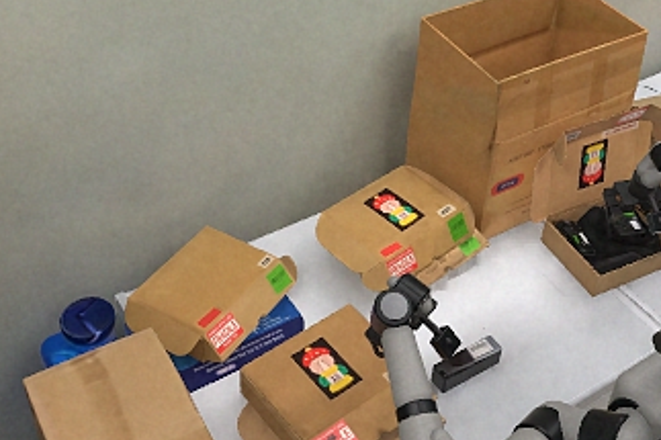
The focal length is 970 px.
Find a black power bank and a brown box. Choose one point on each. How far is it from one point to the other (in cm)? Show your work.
Black power bank: pixel (443, 371), depth ≈ 195.6 cm
Brown box: pixel (559, 195), depth ≈ 229.6 cm
Difference in the image plane ≈ 44.2 cm
Depth difference = 229.6 - 195.6 = 34.0 cm
Straight-line distance = sqrt(difference in the image plane^2 + depth difference^2) = sqrt(44.2^2 + 34.0^2) = 55.8 cm
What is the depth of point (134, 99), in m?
2.00
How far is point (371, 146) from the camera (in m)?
2.52
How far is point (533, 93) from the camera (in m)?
2.13
